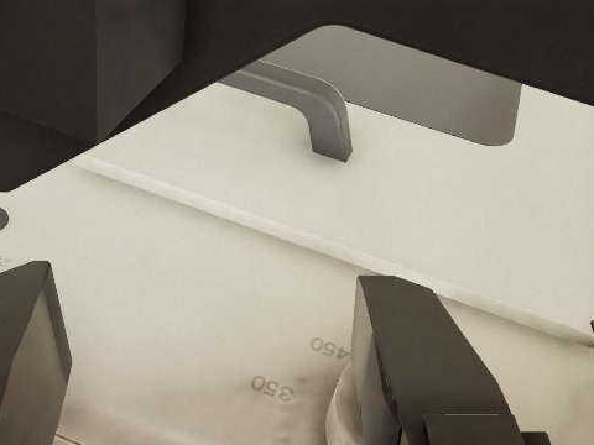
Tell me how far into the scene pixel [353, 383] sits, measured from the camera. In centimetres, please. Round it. The camera is 16 centimetres from pixel [353, 383].
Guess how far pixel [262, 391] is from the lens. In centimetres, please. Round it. About 17 centimetres from the camera.
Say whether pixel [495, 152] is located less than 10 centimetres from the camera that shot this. no
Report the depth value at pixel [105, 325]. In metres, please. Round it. Maybe 0.17 metres.
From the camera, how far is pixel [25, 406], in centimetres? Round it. 10 centimetres or so.
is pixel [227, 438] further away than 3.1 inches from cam yes
